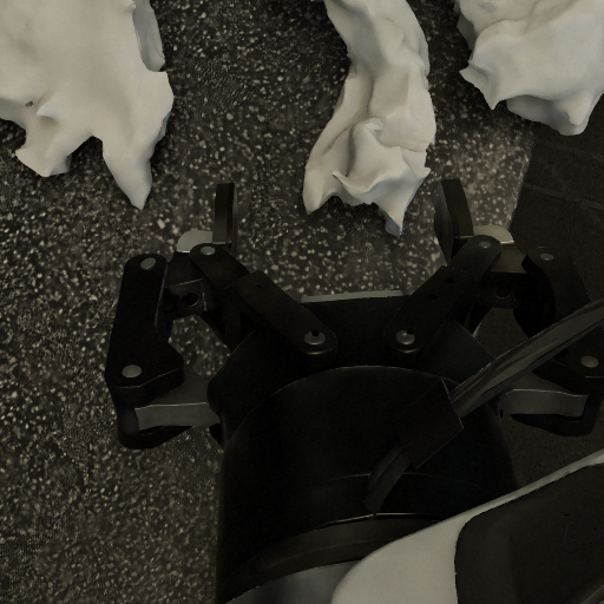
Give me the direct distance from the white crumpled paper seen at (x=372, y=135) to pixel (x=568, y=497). about 26.4cm
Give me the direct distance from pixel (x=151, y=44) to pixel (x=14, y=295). about 14.8cm
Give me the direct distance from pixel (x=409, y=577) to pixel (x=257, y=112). about 34.6cm
